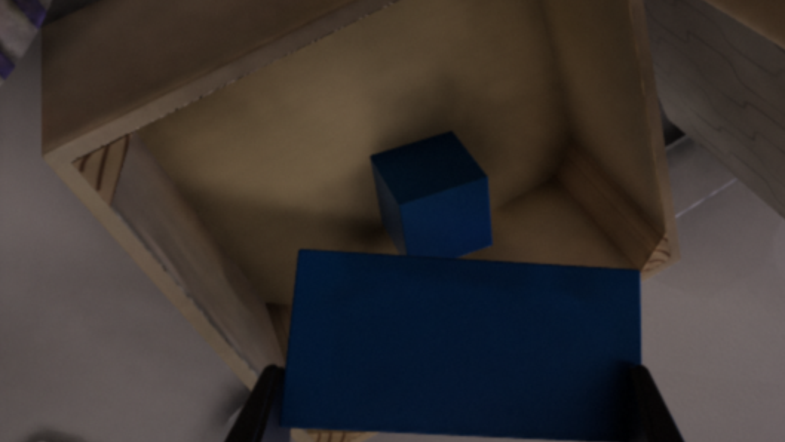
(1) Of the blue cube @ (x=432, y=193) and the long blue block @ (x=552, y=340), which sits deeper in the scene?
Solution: The blue cube
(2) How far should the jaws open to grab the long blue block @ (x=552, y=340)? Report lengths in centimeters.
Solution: 2.8 cm
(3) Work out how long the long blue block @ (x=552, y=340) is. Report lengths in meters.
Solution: 0.058 m
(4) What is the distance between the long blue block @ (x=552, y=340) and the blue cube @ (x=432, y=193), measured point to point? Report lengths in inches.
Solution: 4.2 in
